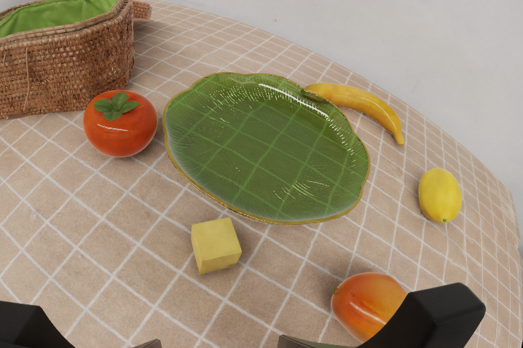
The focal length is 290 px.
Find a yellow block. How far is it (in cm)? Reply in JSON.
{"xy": [210, 239], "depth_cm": 23.5}
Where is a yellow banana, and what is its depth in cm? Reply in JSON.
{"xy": [360, 103], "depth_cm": 41.0}
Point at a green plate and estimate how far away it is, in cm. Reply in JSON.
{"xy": [256, 135], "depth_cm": 34.8}
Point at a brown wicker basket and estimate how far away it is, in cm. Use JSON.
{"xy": [13, 78], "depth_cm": 26.5}
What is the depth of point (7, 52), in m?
0.23
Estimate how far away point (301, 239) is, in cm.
28.6
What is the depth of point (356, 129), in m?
0.40
